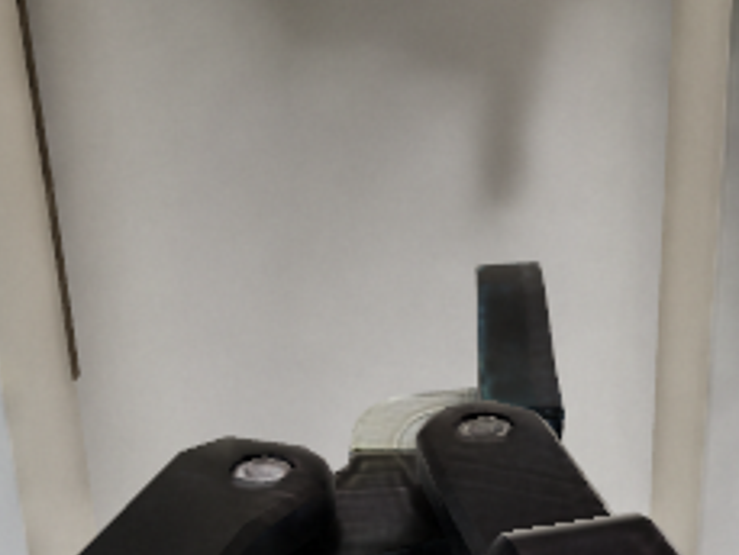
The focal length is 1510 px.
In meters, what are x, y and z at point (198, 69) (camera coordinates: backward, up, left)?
(-0.193, 0.026, 0.021)

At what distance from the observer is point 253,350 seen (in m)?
0.208

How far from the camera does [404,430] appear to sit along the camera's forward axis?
0.135m

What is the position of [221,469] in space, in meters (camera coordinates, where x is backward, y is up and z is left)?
(-0.119, -0.015, 0.012)

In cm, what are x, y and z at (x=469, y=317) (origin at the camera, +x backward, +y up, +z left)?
(-20.4, -0.5, -1.4)

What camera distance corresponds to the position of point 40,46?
7.60 inches

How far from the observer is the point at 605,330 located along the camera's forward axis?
0.204 metres

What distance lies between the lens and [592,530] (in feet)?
0.328

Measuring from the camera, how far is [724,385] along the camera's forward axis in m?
0.179

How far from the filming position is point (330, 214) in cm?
20.0

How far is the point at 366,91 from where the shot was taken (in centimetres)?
19.3

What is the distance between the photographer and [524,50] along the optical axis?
0.625ft
